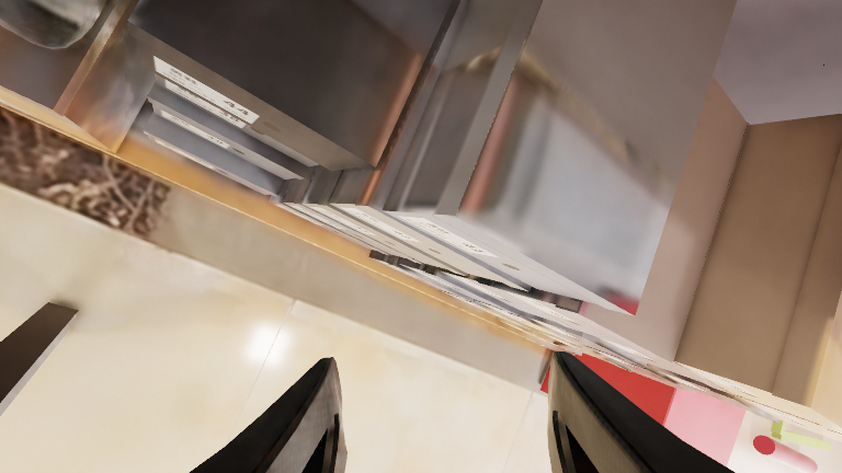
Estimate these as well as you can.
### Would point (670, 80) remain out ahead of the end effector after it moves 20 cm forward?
Yes

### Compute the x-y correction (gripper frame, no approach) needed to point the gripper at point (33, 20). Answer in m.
Left: 0.22 m, up: 0.07 m

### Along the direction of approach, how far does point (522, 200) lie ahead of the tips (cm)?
20 cm

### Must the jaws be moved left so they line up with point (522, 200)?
No

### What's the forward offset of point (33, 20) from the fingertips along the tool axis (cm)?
19 cm

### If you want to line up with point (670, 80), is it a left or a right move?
Right

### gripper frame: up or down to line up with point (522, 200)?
Down

